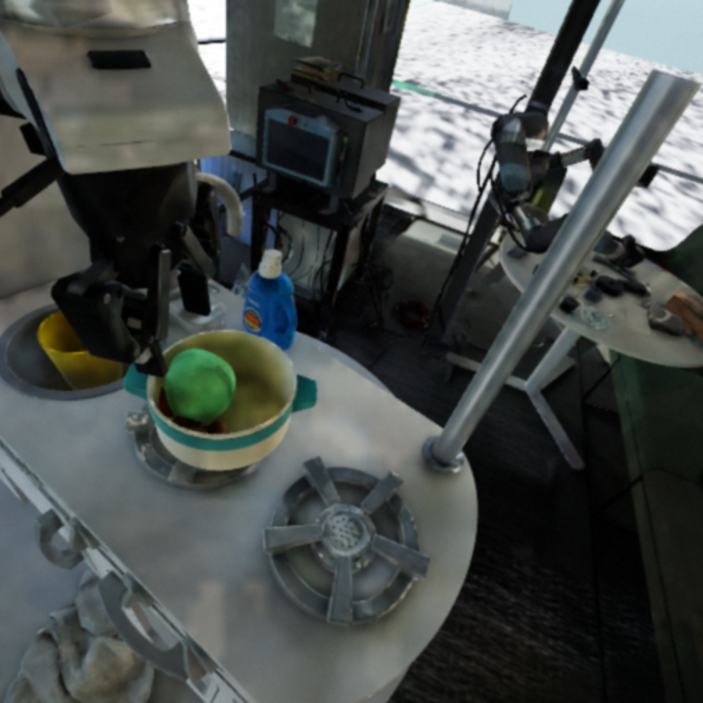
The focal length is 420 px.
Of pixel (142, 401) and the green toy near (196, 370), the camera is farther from pixel (142, 401).
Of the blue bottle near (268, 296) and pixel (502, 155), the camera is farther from pixel (502, 155).
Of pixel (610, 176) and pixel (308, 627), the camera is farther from pixel (308, 627).
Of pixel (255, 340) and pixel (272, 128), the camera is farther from pixel (272, 128).
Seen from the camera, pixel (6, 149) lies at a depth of 42.5 centimetres.
